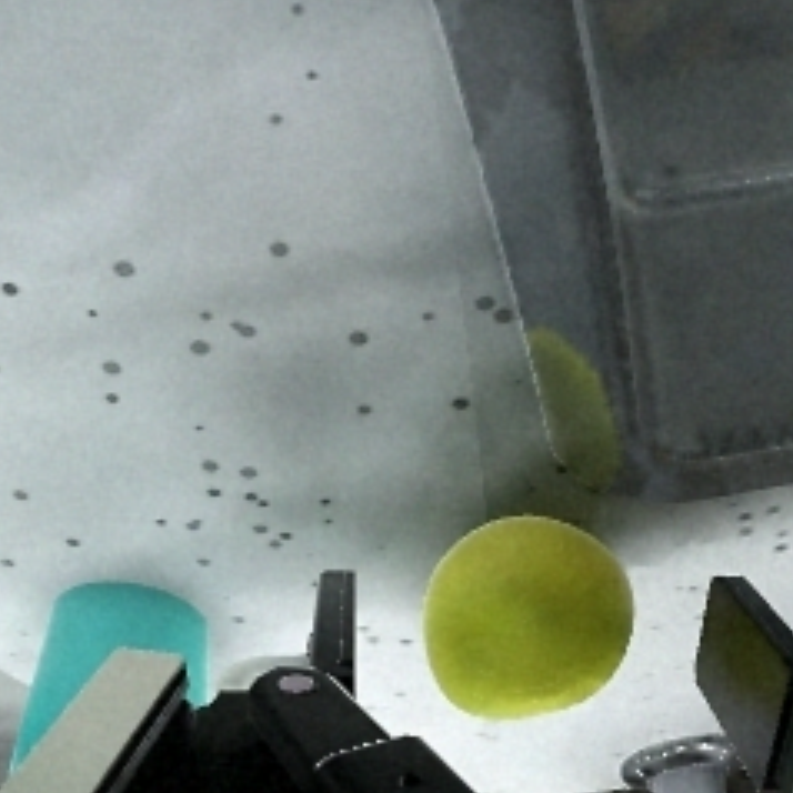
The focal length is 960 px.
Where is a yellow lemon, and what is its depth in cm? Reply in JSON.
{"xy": [518, 638], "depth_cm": 15.7}
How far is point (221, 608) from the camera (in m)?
0.219
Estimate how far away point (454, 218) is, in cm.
13.1
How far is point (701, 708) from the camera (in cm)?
27.0
